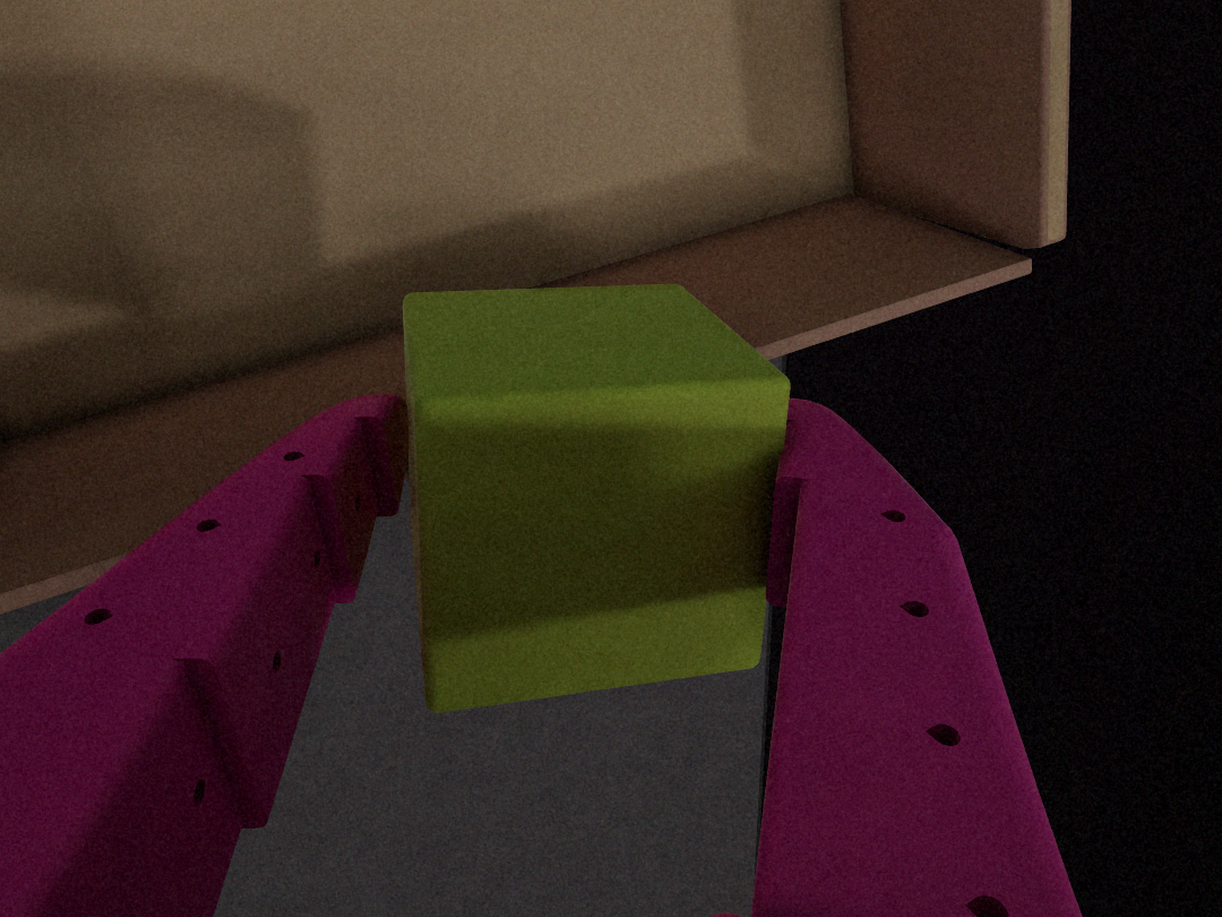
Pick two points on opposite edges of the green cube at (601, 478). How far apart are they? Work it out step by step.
True size ~ 3.9 cm
Edges: (594, 286), (609, 688)
Size in pixels = sqrt((609 - 594)**2 + (688 - 286)**2) = 402 px
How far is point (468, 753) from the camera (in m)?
0.194
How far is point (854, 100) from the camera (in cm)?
17.1
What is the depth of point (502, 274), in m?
0.160
